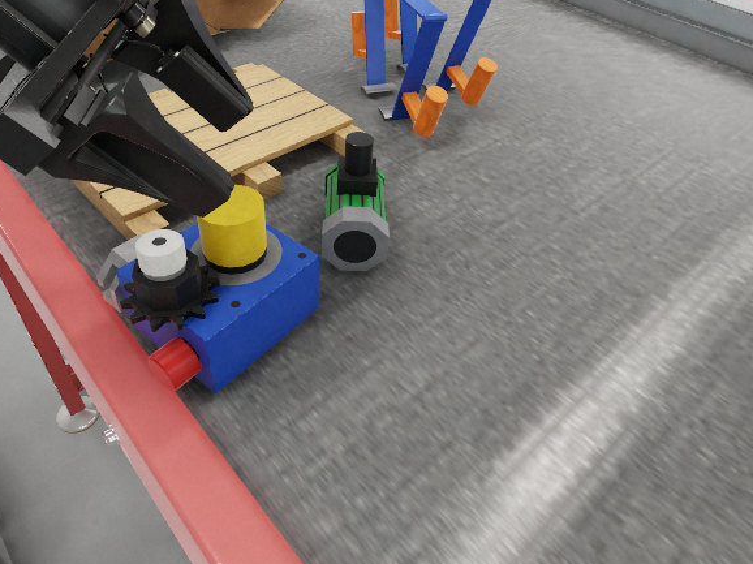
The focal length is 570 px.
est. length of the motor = 110 mm
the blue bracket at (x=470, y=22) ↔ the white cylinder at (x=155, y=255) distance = 454 mm
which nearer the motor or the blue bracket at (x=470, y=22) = The motor
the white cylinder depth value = 316 mm
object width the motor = 47 mm
